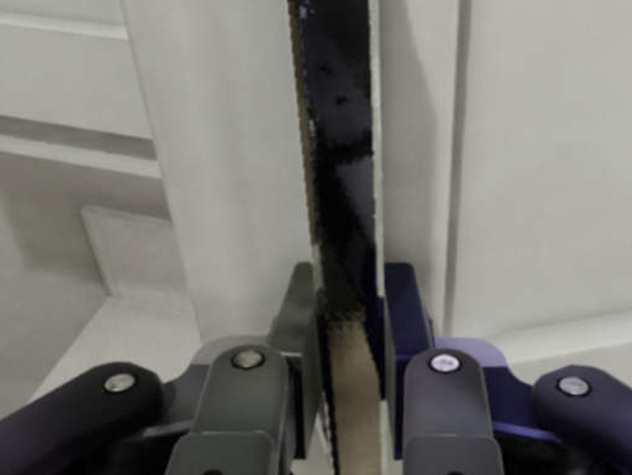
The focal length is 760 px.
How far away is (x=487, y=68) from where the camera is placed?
0.489 feet

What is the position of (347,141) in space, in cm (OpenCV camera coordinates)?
(0.5, -1.4, 10.8)

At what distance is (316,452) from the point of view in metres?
0.21

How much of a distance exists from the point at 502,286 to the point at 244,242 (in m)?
0.07

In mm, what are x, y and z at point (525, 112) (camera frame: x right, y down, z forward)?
(45, -27, 158)

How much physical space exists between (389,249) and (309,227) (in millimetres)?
49

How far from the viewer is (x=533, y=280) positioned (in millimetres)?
193

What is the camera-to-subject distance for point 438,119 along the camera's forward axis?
14.4 centimetres

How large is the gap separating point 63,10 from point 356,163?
0.985 feet

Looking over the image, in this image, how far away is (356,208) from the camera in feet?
0.38

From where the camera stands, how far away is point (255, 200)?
15.1 centimetres

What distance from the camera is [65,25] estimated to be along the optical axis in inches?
14.32

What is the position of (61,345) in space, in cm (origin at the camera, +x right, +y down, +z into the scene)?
(-38.0, 15.9, 120.9)

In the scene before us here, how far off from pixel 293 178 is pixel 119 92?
0.819 ft

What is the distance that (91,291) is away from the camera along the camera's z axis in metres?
1.09

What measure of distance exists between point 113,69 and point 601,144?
0.26 m

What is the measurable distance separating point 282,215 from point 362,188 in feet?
0.14

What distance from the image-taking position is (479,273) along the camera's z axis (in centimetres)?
18.9
